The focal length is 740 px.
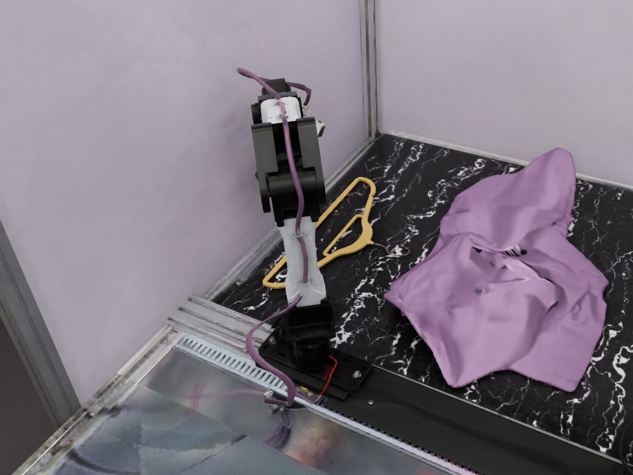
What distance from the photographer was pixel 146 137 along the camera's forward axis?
1.241 meters

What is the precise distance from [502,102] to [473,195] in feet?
0.951

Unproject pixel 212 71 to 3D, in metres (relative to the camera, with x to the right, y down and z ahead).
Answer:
(-0.189, -0.302, 1.342)

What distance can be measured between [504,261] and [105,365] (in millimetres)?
755

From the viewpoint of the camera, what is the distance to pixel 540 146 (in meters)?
1.744

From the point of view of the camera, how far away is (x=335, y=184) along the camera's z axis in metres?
1.737

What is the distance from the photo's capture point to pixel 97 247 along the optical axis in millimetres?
1215

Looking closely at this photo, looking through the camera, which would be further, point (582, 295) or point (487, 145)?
point (487, 145)

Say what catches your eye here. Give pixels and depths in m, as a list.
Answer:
- purple cloth (528,283): 1.340 m
- yellow hanger (358,245): 1.540 m

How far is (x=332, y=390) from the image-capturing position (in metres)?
1.240

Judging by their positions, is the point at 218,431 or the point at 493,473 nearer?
the point at 493,473

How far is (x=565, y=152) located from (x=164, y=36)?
2.805 ft

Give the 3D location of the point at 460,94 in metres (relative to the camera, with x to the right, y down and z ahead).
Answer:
(0.346, -0.344, 1.775)

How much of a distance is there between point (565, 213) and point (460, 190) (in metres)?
0.260

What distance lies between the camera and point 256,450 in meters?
1.171

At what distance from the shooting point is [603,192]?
5.355 feet

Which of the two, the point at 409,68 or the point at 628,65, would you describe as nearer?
the point at 628,65

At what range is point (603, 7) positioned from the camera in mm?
1520
